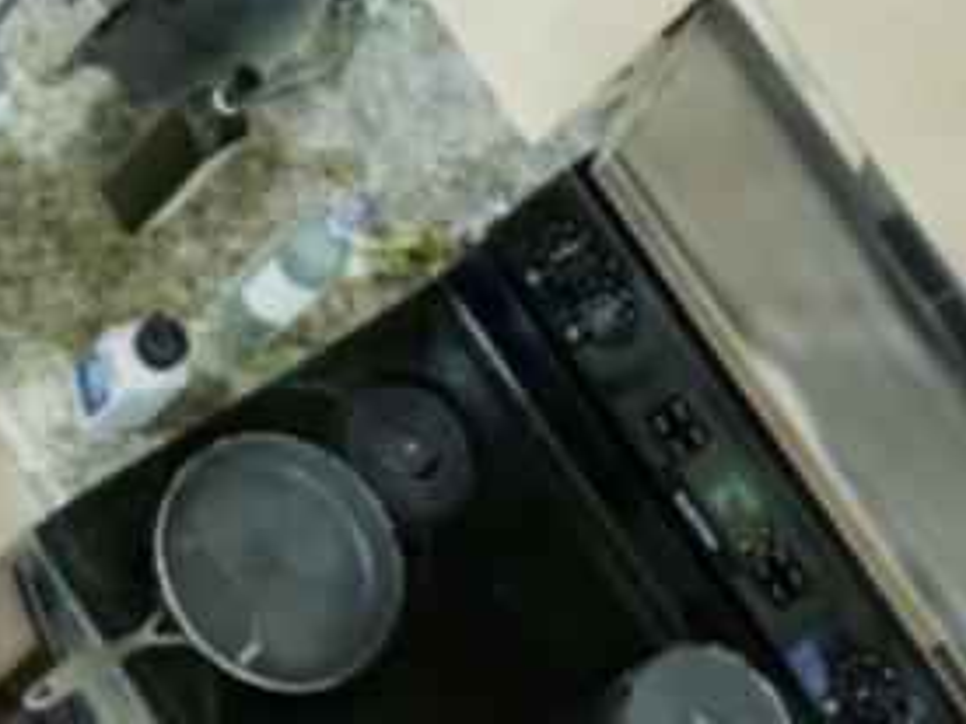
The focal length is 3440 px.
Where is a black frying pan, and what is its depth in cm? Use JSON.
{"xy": [292, 575], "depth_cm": 357.4}
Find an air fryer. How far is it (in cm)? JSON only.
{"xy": [138, 47], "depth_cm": 374.7}
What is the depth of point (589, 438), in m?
3.747
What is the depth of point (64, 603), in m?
3.526
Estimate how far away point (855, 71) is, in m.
2.930
